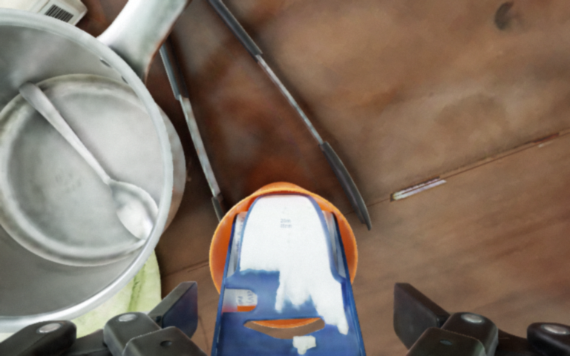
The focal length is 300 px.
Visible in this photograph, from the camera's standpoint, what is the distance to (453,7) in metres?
0.22

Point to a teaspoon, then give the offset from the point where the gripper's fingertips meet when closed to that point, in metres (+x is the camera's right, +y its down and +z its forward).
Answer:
(125, 202), offset (-0.120, -0.038, 0.073)

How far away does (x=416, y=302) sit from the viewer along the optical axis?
110 mm

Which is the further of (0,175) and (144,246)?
(0,175)

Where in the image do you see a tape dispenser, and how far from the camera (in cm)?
[286,236], 13.3 cm

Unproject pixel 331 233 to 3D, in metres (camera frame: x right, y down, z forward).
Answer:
(0.023, 0.028, 0.150)

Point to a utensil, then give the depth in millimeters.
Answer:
(243, 35), 199 millimeters

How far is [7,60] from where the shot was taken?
0.17m

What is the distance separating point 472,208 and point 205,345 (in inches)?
9.82

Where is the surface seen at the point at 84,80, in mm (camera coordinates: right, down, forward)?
(-141, -69, 213)

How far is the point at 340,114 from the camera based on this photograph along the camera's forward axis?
0.23 m

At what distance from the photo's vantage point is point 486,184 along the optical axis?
0.24 meters

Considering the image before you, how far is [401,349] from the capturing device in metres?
0.26

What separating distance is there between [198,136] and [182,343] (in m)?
0.18

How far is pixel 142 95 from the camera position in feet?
0.48

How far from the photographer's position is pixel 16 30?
5.89 inches

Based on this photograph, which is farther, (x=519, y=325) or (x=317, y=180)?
(x=519, y=325)

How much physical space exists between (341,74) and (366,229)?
0.12 meters

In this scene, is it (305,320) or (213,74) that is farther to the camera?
(213,74)

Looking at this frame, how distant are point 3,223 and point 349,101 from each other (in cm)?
25.9
